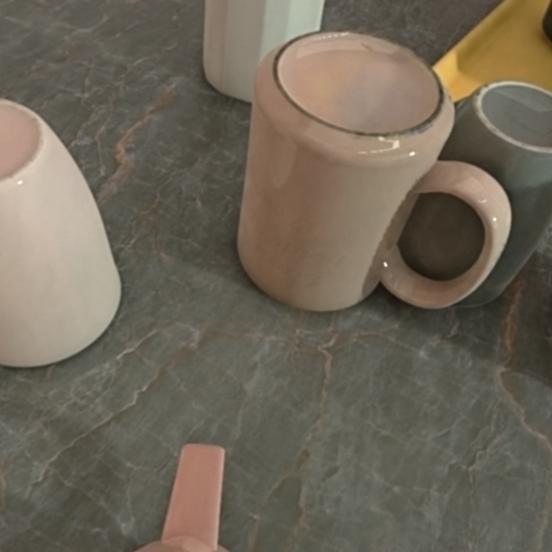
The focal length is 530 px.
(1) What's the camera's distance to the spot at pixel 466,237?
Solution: 26.1 cm
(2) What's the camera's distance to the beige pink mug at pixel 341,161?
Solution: 20.3 cm
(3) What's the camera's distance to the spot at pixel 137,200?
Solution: 32.2 cm
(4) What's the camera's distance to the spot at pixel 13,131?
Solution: 20.0 cm
